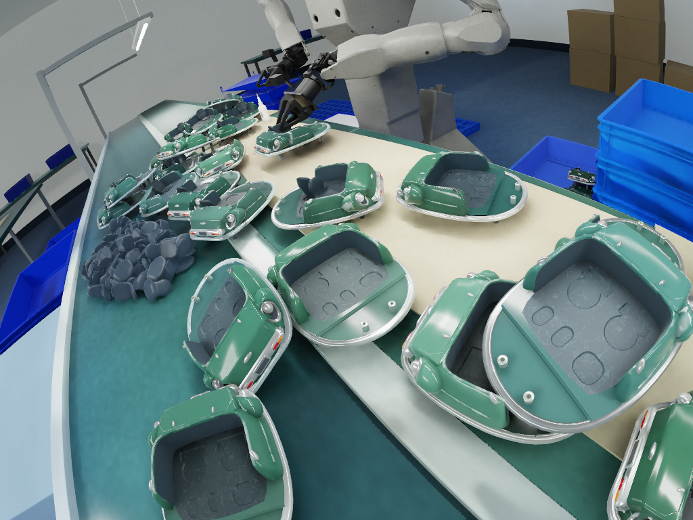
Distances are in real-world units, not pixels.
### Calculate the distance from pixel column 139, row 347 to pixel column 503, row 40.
Approx. 39.5 inches.

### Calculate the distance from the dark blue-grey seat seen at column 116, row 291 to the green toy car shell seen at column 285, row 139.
Approx. 19.2 inches.

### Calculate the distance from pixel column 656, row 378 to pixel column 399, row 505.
Approx. 9.3 inches.

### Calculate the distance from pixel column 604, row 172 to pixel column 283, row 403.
Approx. 35.5 inches.

